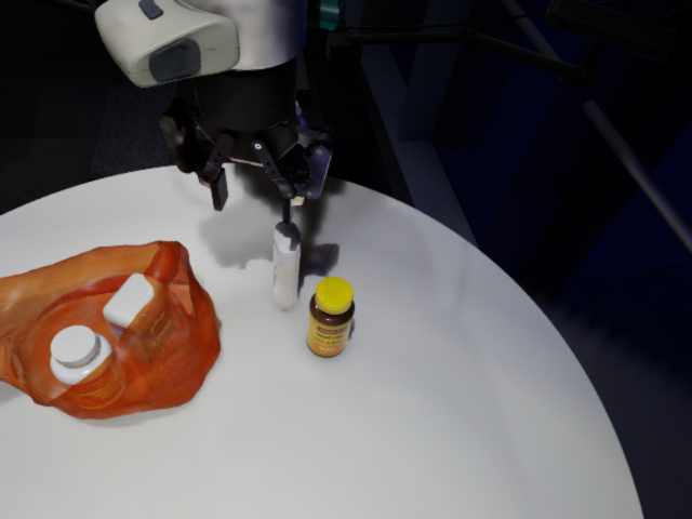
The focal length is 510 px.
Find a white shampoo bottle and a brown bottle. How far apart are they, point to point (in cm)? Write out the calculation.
White shampoo bottle: at (287, 281), depth: about 59.8 cm
Brown bottle: at (325, 342), depth: about 57.9 cm
Difference across the image: about 8.2 cm
Depth difference = 59.8 - 57.9 = 1.9 cm
Total distance = sqrt(difference across the image^2 + depth difference^2) = sqrt(8.2^2 + 1.9^2) = 8.4 cm
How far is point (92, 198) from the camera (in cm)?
72.5
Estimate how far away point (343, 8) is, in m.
0.410
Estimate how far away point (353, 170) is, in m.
1.018
